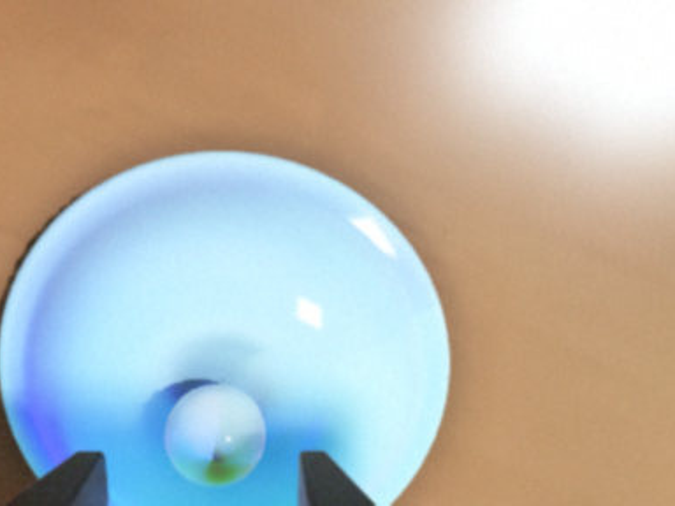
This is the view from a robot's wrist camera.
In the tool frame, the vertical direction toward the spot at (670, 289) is up.
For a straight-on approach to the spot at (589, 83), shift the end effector 8.1 cm to the right and 6.1 cm up.
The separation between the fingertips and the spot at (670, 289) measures 11.7 cm.
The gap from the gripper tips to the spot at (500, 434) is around 8.6 cm.
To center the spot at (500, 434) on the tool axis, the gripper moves 6.8 cm to the right and 2.2 cm down.
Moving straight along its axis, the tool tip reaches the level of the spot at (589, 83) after 5.4 cm.
